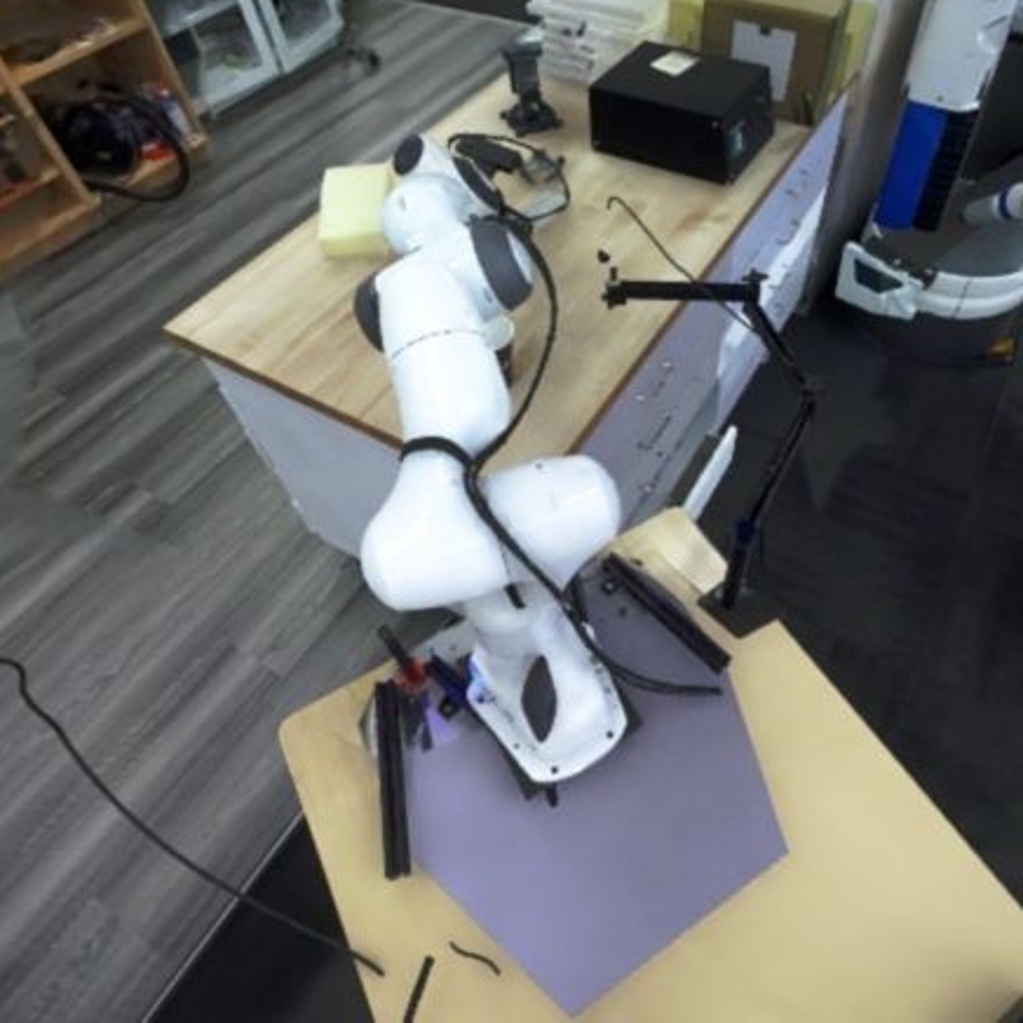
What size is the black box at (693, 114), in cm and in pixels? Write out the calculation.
Actual span ≈ 43.3 cm
Opposite edges: (589, 93), (774, 131)
Apparent span = √((774 − 589)² + (131 − 93)²) = 189 px
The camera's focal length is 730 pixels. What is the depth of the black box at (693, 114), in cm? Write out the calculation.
Depth = focal length × actual span / apparent span = 730 × 43.3 / 189 = 167.2 cm
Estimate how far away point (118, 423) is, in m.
2.375
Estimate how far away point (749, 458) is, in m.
2.224
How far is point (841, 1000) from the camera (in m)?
0.790
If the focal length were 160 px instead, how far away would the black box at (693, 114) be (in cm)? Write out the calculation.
Depth = focal length × actual span / apparent span = 160 × 43.3 / 189 = 36.7 cm
